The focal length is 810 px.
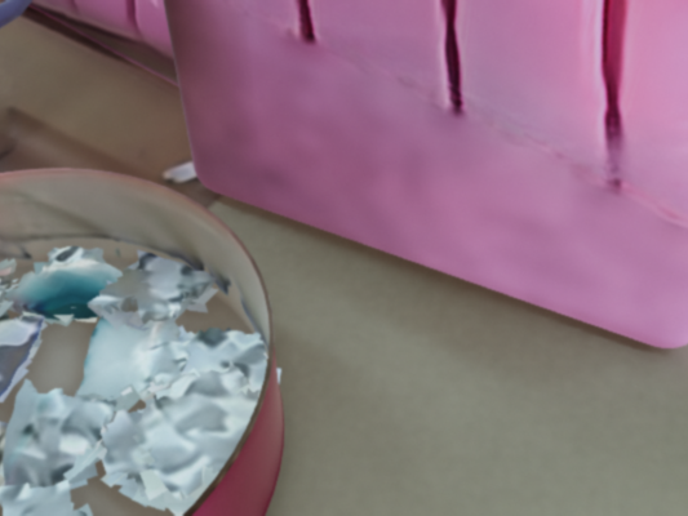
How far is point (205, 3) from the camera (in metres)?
0.460

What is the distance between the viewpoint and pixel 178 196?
1.535ft

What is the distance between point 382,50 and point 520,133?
0.084 meters

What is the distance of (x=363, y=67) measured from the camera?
440 mm

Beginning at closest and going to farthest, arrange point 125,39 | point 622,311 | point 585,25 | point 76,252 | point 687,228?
point 585,25 < point 687,228 < point 622,311 < point 76,252 < point 125,39

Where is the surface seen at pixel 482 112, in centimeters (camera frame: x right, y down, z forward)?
(7.2, -7.5, 42.3)

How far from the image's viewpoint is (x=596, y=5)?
35.9 cm

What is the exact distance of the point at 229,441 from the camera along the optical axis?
1.290 feet

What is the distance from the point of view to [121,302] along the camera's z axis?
47.7cm

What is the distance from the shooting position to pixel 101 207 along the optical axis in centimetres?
50.4

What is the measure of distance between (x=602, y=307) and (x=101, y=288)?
30.0 cm

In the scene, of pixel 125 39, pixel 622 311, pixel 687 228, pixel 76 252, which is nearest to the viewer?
pixel 687 228

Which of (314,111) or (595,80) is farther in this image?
(314,111)

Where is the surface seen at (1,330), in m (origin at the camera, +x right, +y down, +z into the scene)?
(-0.208, 0.044, 0.487)

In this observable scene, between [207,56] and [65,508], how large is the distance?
0.268 metres

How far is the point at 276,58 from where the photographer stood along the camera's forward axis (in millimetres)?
464

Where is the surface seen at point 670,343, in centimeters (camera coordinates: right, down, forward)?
(18.9, 5.0, 47.5)

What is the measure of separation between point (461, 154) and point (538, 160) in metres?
0.043

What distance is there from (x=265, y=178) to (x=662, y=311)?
25.8 cm

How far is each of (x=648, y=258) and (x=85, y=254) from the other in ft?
1.102

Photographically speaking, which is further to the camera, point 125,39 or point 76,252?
point 125,39

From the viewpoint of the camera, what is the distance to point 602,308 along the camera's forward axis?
0.478 m
